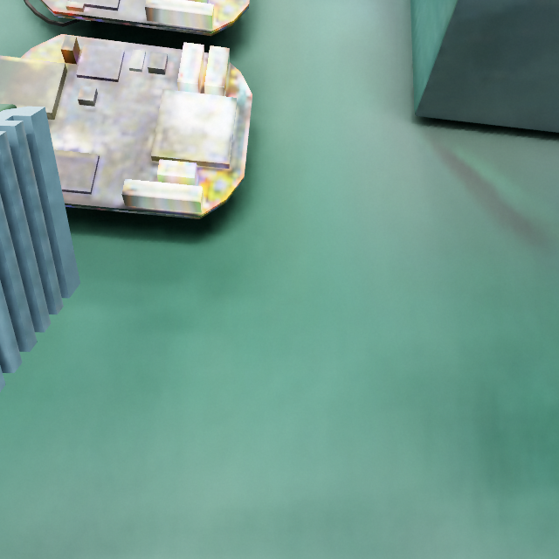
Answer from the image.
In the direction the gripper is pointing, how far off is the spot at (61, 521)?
1.3 cm
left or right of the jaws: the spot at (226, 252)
Left
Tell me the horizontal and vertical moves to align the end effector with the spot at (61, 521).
5.8 cm to the left, then 7.3 cm down
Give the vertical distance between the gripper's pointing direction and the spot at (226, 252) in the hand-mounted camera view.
4.0 cm down
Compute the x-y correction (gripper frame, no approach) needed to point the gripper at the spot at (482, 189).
3.6 cm to the right, then 3.4 cm down
